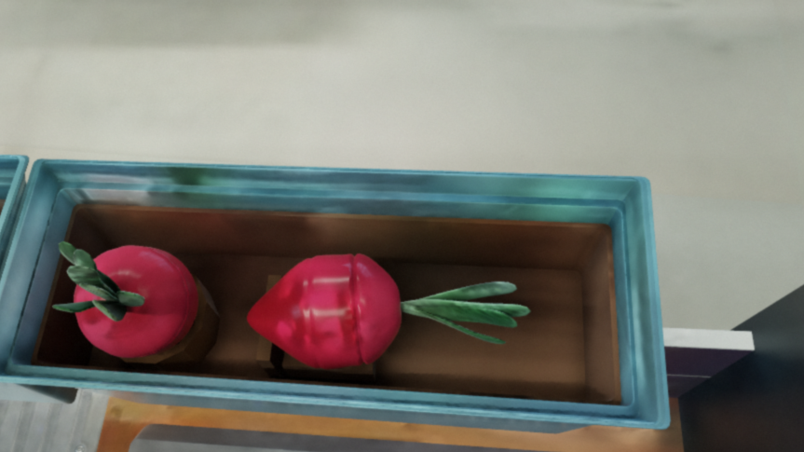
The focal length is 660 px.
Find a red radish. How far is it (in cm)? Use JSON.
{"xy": [163, 303], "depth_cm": 26.4}
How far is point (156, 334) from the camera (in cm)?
26.6
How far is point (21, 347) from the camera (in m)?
0.274
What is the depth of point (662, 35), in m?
1.208
